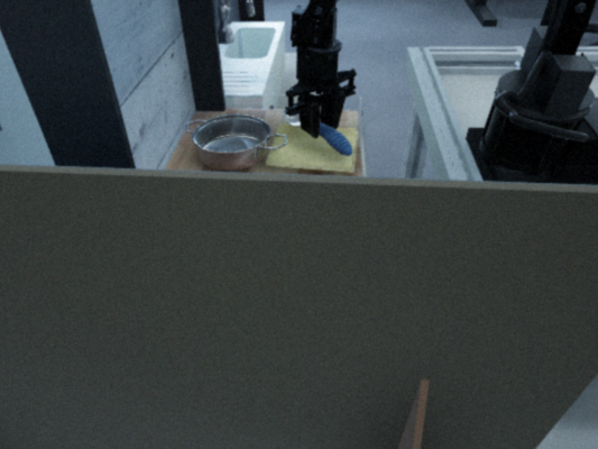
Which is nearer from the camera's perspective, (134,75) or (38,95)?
(38,95)

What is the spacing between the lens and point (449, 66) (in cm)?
88.7

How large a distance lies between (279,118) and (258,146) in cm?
12.8

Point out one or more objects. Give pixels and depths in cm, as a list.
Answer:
- spoon [333,136]: 55.0 cm
- silver metal pot [217,134]: 61.5 cm

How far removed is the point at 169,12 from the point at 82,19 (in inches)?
11.67

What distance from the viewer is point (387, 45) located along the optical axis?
231.6cm

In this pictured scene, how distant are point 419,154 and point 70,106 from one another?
32.45 inches

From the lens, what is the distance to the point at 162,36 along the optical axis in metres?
0.536

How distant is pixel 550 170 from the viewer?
53.8 cm

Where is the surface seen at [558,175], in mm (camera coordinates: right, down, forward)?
(293, -55, 534)

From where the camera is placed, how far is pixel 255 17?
3.368 ft

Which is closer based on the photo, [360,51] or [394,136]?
[394,136]

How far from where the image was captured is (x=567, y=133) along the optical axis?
457 millimetres

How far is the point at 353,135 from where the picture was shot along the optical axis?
0.611 metres

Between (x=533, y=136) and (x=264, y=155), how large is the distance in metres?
0.306

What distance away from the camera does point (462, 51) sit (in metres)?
0.895

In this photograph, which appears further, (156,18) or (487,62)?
(487,62)

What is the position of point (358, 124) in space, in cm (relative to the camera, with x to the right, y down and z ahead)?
(8.3, -14.1, 64.8)
